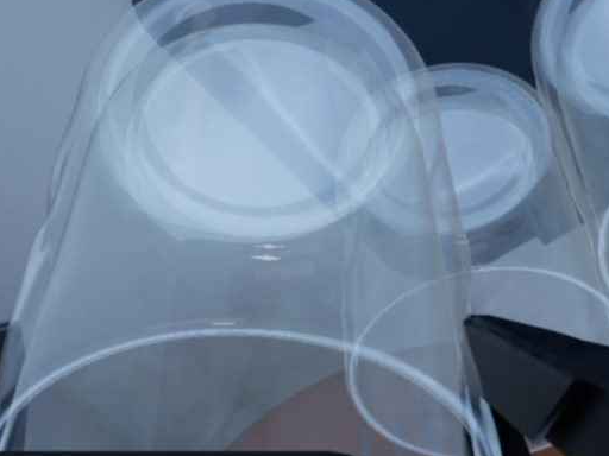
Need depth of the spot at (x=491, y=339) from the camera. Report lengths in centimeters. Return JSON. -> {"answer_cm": 12.9}
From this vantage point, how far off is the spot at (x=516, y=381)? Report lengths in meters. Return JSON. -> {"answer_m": 0.117}
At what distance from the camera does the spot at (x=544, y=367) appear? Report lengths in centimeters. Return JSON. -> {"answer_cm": 10.7}
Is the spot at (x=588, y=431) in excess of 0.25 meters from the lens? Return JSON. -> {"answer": false}
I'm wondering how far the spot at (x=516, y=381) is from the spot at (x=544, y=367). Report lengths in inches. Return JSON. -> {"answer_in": 0.4}
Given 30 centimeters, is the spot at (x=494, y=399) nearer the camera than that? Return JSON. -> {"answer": true}
